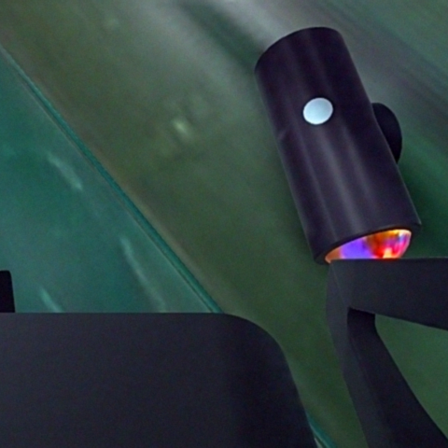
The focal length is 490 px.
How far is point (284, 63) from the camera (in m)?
0.215
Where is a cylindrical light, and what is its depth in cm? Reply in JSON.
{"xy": [302, 101], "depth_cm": 20.6}
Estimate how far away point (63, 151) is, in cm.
25.4
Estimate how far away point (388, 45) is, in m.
0.261
